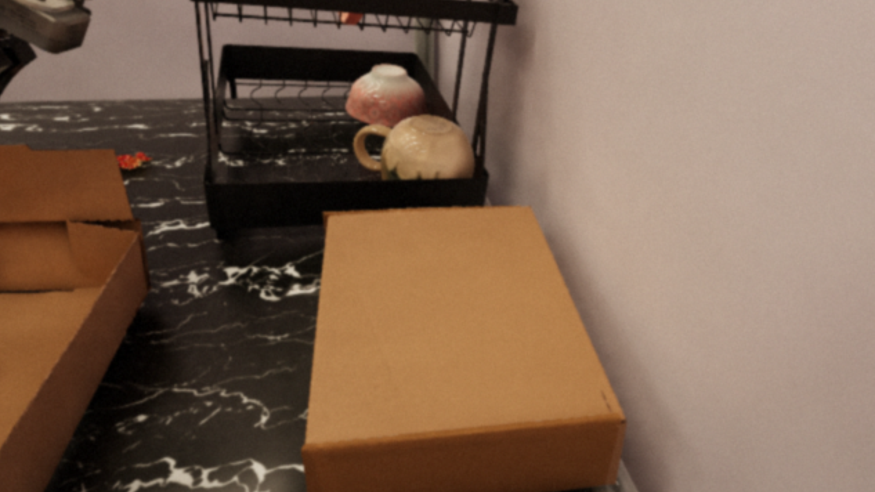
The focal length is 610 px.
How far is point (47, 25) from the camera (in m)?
0.39
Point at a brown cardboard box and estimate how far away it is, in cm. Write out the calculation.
Pixel: (444, 319)
Edge pixels: (312, 368), (587, 332)
Span in pixels = sqrt((587 - 312)^2 + (368 - 332)^2) = 277 px
True span ≈ 18.3 cm
Depth = focal length * true span / span in pixels = 610 * 18.3 / 277 = 40.3 cm
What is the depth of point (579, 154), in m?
0.50
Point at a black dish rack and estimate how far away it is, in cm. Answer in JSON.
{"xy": [252, 202], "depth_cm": 57.8}
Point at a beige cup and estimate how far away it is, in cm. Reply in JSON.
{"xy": [447, 147], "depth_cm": 62.5}
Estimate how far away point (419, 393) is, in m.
0.36
